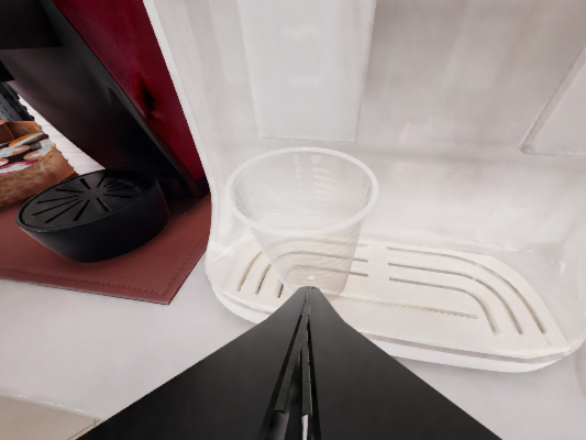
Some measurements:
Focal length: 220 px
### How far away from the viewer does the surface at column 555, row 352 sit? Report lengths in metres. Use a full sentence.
Measured from the camera, the surface at column 555, row 352 is 0.108 metres away.

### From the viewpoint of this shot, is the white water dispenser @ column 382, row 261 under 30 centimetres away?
yes

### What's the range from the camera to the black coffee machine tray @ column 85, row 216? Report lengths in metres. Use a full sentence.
The z-distance from the camera to the black coffee machine tray @ column 85, row 216 is 0.202 metres.

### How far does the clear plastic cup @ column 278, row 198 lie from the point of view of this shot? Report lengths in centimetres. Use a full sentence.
From the lens, the clear plastic cup @ column 278, row 198 is about 13.9 centimetres away.

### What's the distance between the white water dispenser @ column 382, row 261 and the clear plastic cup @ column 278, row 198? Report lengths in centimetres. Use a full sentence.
The distance separating the white water dispenser @ column 382, row 261 and the clear plastic cup @ column 278, row 198 is roughly 9.1 centimetres.

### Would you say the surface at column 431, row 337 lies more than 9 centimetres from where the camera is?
yes

